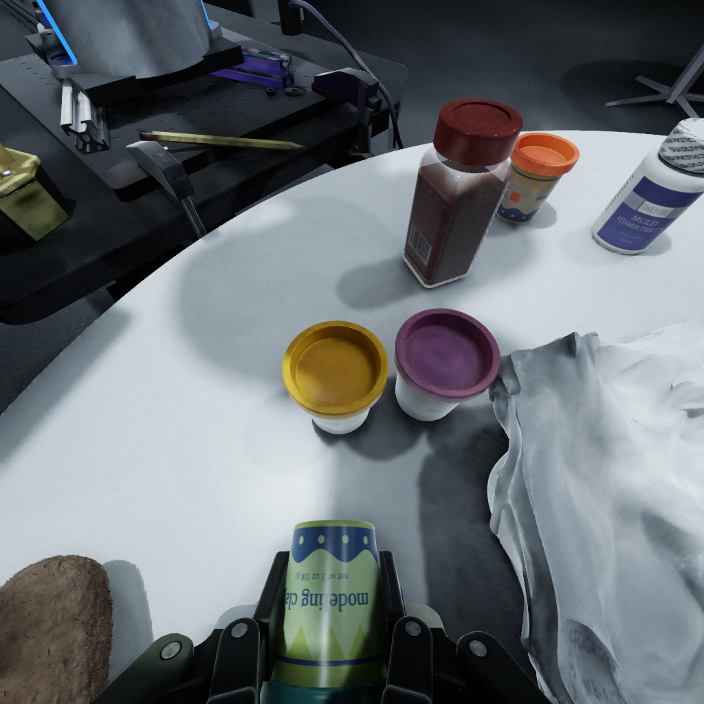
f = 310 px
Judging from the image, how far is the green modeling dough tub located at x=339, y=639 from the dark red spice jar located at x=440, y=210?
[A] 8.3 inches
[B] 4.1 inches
[A] 8.3 inches

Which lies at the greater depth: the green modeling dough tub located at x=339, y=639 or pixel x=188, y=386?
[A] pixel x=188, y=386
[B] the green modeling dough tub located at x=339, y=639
[A] pixel x=188, y=386

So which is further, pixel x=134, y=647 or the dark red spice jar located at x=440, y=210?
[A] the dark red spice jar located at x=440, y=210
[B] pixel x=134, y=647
[A] the dark red spice jar located at x=440, y=210

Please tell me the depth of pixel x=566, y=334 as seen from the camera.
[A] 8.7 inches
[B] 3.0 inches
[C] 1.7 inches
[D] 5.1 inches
[A] 8.7 inches

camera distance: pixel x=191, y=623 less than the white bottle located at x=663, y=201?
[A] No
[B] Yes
[B] Yes

